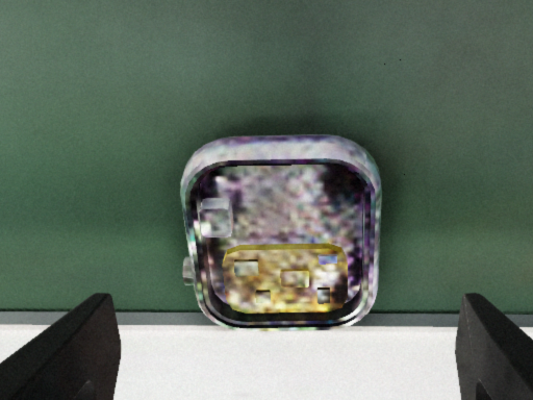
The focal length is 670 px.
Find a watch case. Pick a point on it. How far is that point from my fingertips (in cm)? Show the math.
Where the fingertips would meet: pixel (287, 319), depth: about 11.9 cm
Watch case: pixel (247, 196), depth: about 13.4 cm
Forward = object depth - fingertip depth = 13.4 - 11.9 = 1.5 cm
Right of the fingertips: about -0.8 cm
Down from the fingertips: about -2.1 cm
Distance = sqrt(forward^2 + right^2 + down^2) = sqrt(1.5^2 + (-0.8)^2 + (-2.1)^2) = 2.7 cm
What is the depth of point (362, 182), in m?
0.128
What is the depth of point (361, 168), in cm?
12.5
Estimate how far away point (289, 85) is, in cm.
12.8
